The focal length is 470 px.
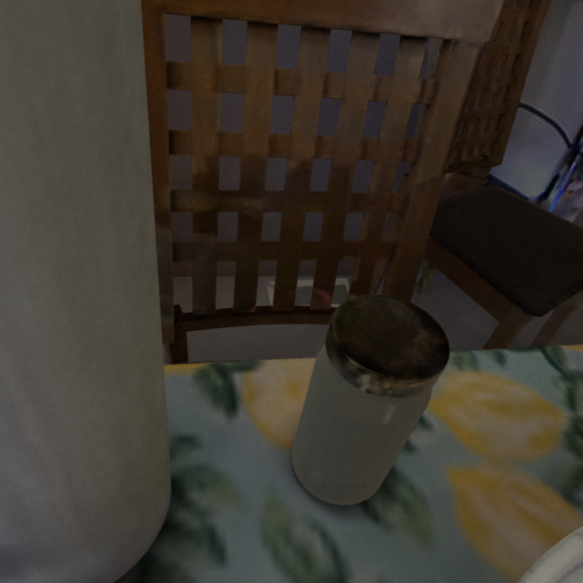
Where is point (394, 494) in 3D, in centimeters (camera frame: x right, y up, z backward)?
(5.5, -11.0, -24.2)

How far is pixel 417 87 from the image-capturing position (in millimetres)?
573

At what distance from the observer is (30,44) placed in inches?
2.72

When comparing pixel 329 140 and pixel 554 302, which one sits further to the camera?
pixel 554 302

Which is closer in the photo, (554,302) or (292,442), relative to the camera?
(292,442)

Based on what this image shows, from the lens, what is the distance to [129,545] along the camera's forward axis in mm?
181

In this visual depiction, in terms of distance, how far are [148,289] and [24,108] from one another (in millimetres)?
61

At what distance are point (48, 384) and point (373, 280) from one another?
1.282 m

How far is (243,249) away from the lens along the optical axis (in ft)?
2.039

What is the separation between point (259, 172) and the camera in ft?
1.902

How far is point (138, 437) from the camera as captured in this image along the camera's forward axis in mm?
148

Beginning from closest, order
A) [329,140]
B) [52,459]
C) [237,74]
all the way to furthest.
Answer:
1. [52,459]
2. [237,74]
3. [329,140]

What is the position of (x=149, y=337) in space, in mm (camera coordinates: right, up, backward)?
(-41, -14, -135)

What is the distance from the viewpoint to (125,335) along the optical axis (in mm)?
119

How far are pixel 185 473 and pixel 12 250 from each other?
0.606ft

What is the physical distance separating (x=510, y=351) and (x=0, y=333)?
0.336m

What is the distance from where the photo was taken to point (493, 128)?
1.227m
